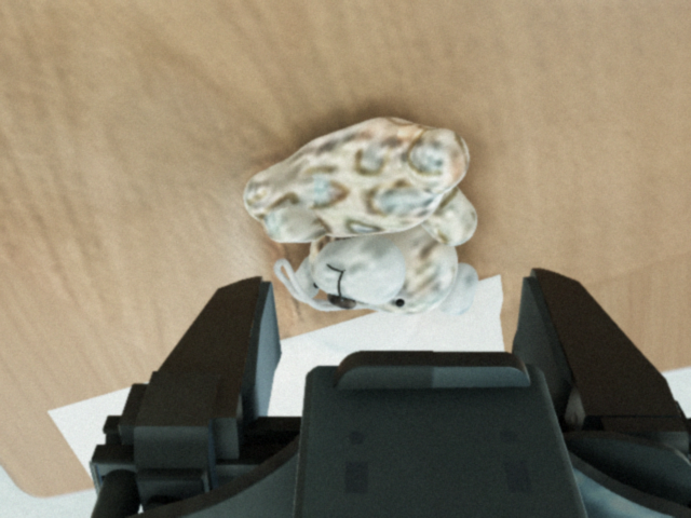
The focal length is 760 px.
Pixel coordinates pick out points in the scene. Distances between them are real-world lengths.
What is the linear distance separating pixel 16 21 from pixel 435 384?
0.16 metres

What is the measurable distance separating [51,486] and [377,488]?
25.2 cm

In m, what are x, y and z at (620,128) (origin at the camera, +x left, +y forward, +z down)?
(-0.078, 0.215, -0.037)

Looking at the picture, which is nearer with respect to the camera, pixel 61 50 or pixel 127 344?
pixel 61 50

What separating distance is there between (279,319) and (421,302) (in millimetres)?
56

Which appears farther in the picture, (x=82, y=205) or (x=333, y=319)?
(x=333, y=319)

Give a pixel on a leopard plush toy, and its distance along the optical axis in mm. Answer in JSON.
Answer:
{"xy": [406, 229], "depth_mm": 205}

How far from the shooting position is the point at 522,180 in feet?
0.73

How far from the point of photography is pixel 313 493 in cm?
7.4

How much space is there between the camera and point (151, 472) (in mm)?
112

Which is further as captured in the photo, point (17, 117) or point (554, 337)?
point (17, 117)

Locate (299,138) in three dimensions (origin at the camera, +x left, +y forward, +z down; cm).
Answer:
(1.3, 21.4, -3.4)

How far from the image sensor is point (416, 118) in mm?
211

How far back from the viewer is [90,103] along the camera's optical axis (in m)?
0.21

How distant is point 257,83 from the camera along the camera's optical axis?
205mm

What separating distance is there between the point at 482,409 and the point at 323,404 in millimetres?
18

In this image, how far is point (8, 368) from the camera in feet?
0.84

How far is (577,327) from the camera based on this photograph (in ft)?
0.45
